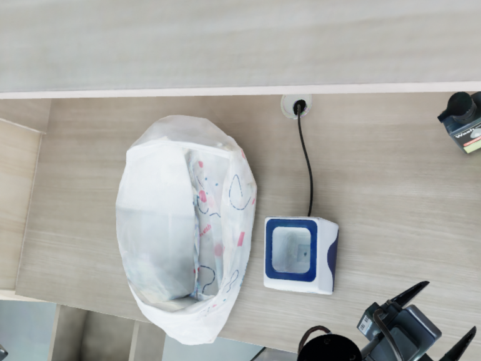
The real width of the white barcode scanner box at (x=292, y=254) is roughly one hundred ten millimetres.
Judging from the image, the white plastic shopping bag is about three hundred fifty-six millimetres long.
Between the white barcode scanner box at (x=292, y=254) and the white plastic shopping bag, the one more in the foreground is the white barcode scanner box.
